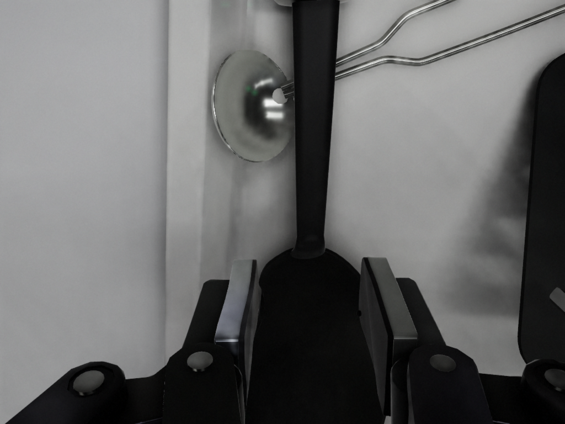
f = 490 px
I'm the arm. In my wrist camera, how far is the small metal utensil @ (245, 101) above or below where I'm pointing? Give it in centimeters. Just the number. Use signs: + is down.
-4

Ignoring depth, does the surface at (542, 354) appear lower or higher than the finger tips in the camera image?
Lower

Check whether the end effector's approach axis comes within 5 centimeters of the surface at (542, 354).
No

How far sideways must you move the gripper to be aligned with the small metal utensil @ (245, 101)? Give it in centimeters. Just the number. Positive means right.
-2

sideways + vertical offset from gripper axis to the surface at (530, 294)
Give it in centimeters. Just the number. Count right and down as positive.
(7, 2)

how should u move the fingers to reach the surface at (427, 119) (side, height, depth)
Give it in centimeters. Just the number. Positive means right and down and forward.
(5, -3, 6)

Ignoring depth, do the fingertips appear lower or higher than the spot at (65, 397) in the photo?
Higher

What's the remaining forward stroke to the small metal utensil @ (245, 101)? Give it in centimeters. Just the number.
6

